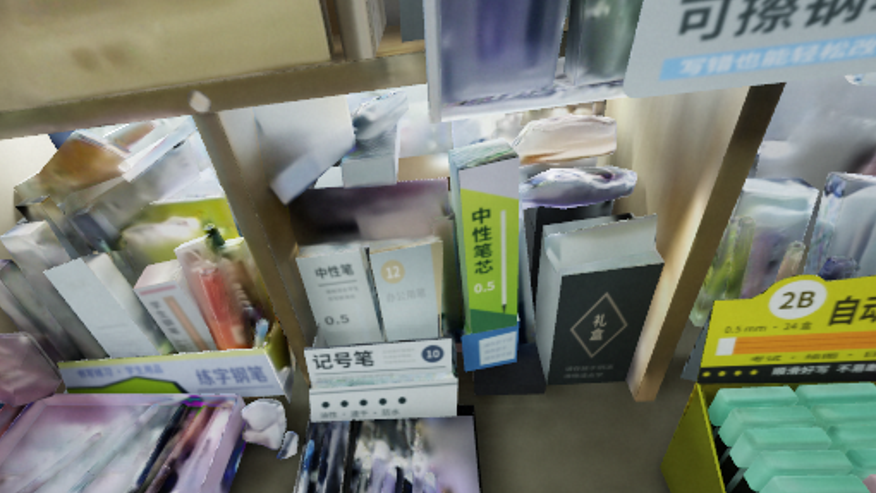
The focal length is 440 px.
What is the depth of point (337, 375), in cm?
41.9
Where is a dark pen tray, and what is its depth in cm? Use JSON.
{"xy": [440, 447], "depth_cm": 42.0}
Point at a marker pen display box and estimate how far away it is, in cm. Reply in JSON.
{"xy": [337, 449], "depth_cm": 43.5}
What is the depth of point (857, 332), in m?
0.28
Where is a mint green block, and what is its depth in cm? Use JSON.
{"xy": [830, 395], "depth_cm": 29.0}
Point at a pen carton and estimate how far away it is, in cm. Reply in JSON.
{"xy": [416, 299], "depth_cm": 41.8}
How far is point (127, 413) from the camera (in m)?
0.49
